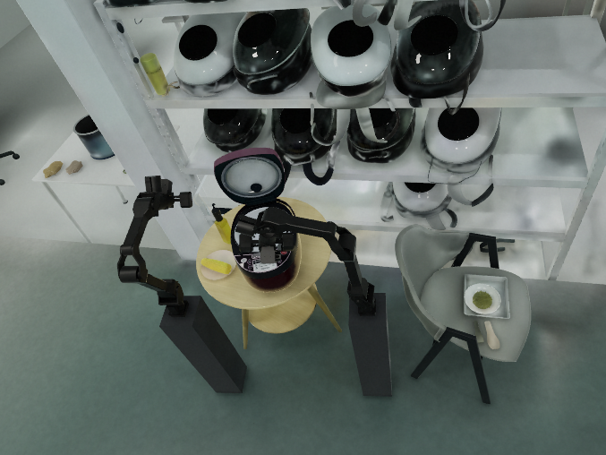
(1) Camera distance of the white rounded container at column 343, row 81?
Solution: 1.72 m
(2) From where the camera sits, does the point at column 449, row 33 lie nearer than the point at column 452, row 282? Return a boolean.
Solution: True
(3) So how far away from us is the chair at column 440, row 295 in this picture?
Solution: 2.00 m
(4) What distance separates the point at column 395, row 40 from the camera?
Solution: 2.09 m
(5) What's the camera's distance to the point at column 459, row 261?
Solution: 2.12 m
